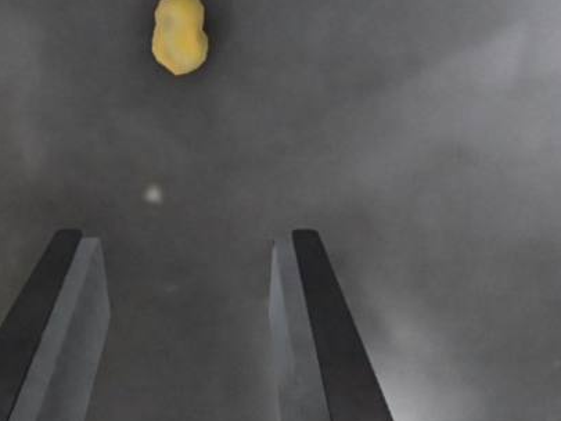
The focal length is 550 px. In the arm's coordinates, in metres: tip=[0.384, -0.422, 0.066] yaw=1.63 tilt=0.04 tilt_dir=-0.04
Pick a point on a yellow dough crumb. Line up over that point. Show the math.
Yellow dough crumb: pixel (186, 17)
Spot straight below the gripper: (196, 175)
Error right in the picture ≈ -0.001 m
Error up in the picture ≈ 0.036 m
Picture right, in the arm's axes = (cos(yaw), sin(yaw)) = (cos(1.63), sin(1.63)) = (-0.059, 0.998)
Picture up, in the arm's axes = (-sin(yaw), cos(yaw)) = (-0.998, -0.059)
Move = error right · picture right + error up · picture up = -0.001 · (-0.059, 0.998) + 0.036 · (-0.998, -0.059) = (-0.036, -0.003) m
Goal = tip + move = (0.384, -0.422) + (-0.036, -0.003) = (0.348, -0.425) m
Distance to move = √((-0.036)² + (-0.003)²) = 0.036 m
Lined up already (within 0.02 m)? 0.036 ≥ 0.02, so no
